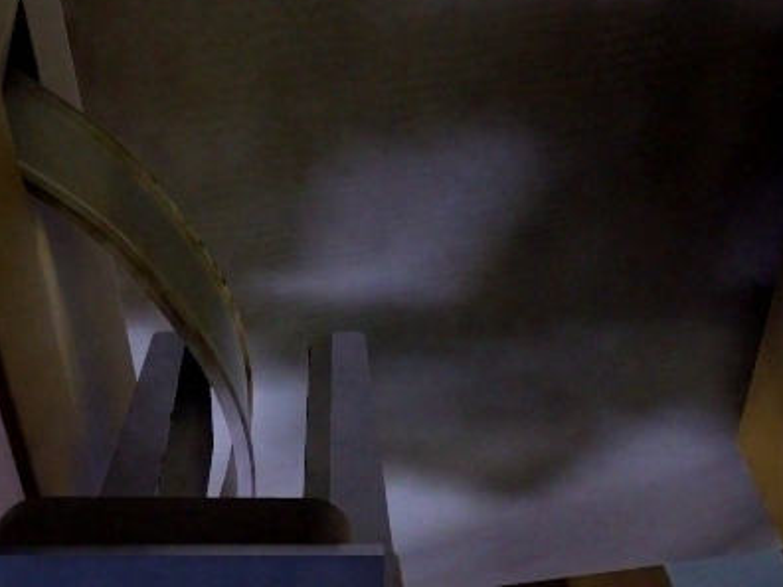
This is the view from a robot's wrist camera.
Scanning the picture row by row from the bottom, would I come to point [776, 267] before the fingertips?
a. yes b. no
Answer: b.
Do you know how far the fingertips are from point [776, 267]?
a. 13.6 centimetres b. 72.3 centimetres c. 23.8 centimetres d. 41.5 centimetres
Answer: c.
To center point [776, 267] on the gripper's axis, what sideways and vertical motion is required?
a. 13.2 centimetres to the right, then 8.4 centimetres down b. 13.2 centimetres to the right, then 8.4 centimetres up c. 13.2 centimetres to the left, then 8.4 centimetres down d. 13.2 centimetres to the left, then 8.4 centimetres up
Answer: a.
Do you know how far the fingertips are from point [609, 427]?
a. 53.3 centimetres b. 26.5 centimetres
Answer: b.
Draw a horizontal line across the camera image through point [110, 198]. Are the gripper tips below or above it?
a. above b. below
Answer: b.
